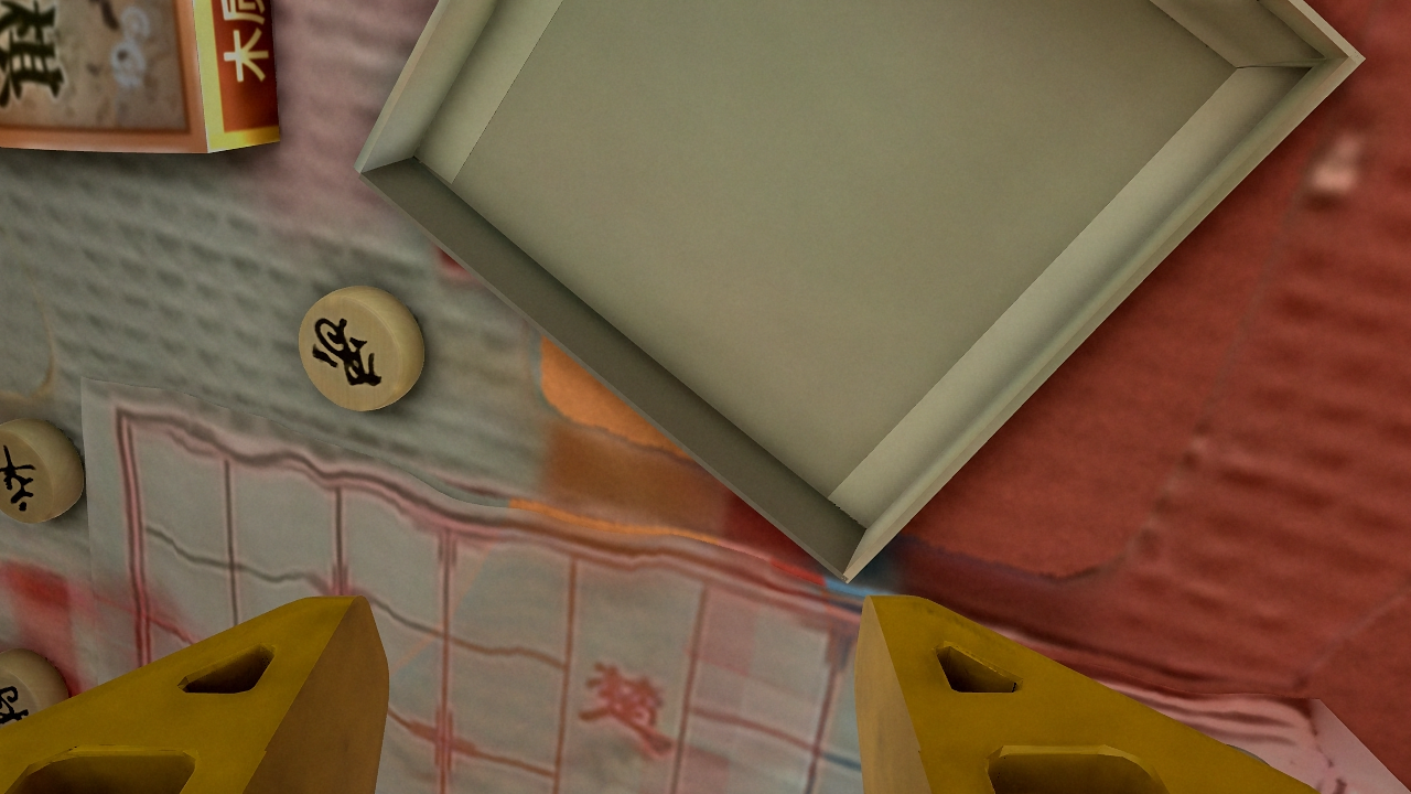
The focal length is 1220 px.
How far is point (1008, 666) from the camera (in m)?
0.090
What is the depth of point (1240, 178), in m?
0.180
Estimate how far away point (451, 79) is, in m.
0.235
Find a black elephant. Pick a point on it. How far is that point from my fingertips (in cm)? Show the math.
Where the fingertips would meet: at (618, 631), depth ≈ 10.6 cm
Black elephant: at (351, 326), depth ≈ 25.4 cm
Ahead = object depth − fingertip depth = 25.4 − 10.6 = 14.8 cm
Right of the fingertips ≈ -6.6 cm
Down from the fingertips ≈ -3.5 cm
Total distance = √(ahead² + right² + down²) = √(14.8² + (-6.6)² + (-3.5)²) = 16.6 cm
